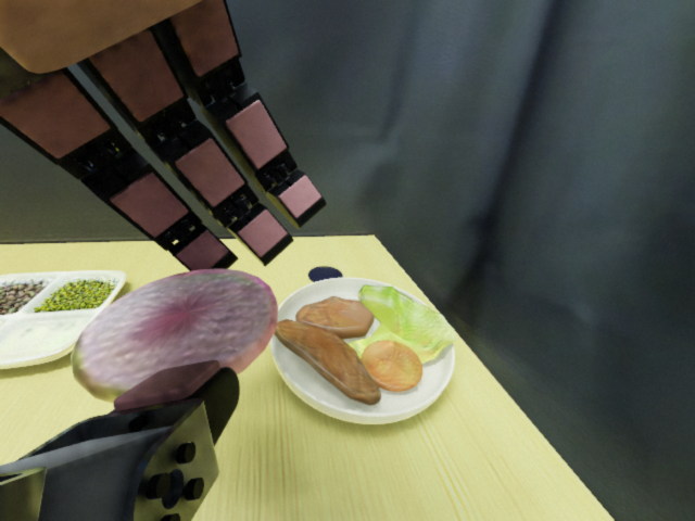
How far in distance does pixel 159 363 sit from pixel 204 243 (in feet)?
0.27

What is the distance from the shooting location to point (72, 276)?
0.38 metres

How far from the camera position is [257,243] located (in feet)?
0.57

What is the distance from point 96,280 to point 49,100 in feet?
1.25

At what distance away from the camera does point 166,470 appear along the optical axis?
5.5cm

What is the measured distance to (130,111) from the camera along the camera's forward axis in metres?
0.12

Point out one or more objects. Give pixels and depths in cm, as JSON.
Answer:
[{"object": "orange round slice", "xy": [396, 357], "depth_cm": 31.5}, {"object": "white divided tray", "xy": [91, 313], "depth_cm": 32.2}, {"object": "toy lettuce leaf", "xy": [407, 331], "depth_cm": 36.1}, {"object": "brown meat", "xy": [316, 351], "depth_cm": 28.8}]

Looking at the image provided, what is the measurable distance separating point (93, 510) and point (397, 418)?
235 mm

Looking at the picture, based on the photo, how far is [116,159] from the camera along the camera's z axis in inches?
5.35

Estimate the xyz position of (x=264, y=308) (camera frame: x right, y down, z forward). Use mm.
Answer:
(-41, 24, 138)

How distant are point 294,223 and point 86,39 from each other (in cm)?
13.4

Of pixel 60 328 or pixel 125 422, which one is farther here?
pixel 60 328

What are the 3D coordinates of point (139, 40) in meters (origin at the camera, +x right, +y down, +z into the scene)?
(-0.077, -0.081, 0.103)

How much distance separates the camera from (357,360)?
29.3 cm

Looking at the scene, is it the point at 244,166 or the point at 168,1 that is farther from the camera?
the point at 244,166

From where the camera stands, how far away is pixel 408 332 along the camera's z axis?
0.36 metres

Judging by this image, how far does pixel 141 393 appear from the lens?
0.250 ft

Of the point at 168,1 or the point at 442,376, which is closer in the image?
the point at 168,1
